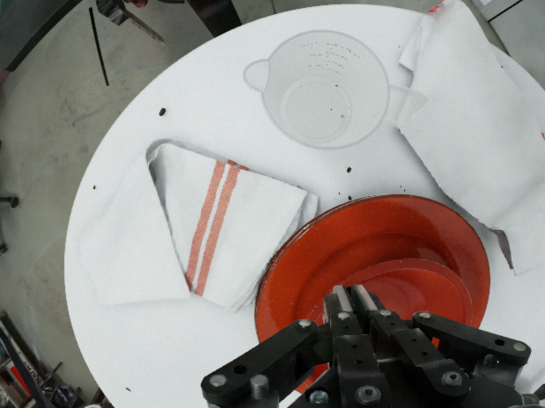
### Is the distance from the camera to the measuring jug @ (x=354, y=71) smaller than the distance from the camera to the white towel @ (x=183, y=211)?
yes

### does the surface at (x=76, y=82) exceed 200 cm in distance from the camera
no

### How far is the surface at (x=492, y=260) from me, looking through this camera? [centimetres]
25.2

